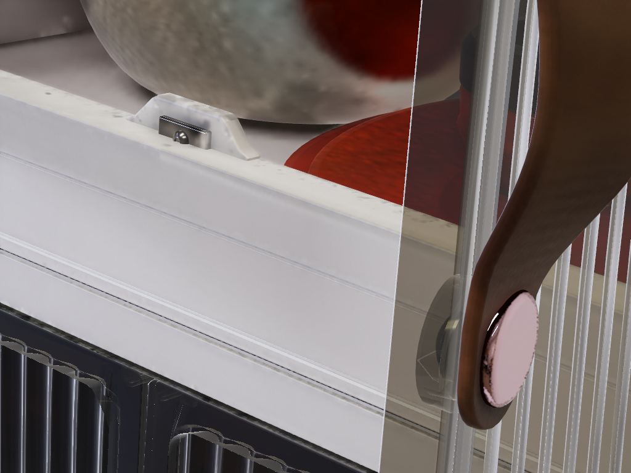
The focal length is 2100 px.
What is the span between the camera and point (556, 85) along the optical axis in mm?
238

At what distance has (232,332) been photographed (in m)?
0.545

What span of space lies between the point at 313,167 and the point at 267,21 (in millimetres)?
82

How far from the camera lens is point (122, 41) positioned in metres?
0.712

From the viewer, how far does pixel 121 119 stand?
57.5cm

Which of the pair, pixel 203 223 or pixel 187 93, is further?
pixel 187 93

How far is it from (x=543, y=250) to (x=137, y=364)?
12.84 inches

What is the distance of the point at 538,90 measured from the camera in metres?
0.238

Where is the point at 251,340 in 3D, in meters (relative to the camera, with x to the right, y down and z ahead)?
(-0.016, 0.027, 0.541)

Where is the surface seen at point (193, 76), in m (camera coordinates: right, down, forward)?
(-0.041, -0.053, 0.699)

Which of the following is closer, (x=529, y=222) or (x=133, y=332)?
(x=529, y=222)

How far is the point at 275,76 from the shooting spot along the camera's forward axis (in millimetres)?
688

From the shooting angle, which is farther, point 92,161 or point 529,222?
point 92,161

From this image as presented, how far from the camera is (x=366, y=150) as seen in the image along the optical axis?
2.088 ft

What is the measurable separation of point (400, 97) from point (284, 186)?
0.612ft

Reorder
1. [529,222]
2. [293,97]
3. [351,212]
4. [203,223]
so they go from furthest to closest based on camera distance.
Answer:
[293,97]
[203,223]
[351,212]
[529,222]

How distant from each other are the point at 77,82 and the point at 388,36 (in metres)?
0.133

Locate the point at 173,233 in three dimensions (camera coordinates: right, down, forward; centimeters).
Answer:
(-3.7, -0.1, 55.4)

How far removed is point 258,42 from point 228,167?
14.7 centimetres

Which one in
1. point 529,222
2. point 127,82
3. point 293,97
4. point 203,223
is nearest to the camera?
point 529,222

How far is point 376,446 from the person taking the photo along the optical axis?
20.44 inches

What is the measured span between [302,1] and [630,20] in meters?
0.432

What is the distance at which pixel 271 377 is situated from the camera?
540 millimetres
